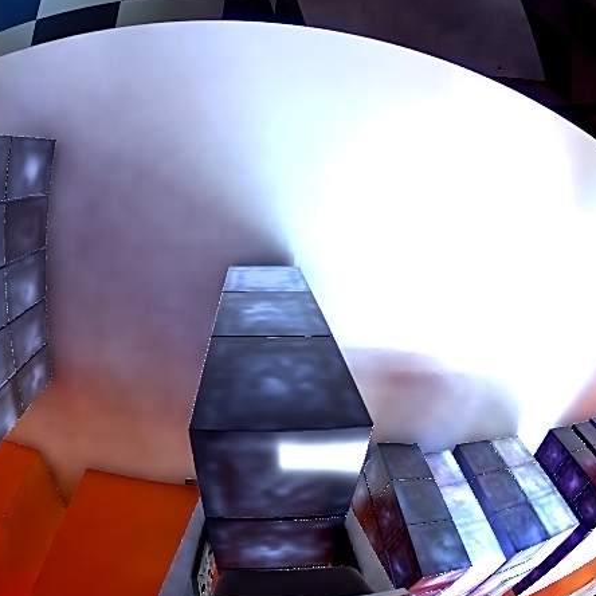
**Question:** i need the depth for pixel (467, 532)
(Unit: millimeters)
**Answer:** 198 millimeters

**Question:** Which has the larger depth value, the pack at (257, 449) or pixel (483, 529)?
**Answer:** pixel (483, 529)

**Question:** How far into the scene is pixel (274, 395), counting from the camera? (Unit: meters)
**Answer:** 0.083 meters

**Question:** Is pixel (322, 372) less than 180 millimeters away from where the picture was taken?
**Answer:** yes

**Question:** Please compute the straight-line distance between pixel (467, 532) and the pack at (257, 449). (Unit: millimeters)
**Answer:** 244 millimeters

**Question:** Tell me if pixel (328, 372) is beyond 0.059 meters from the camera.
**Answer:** yes

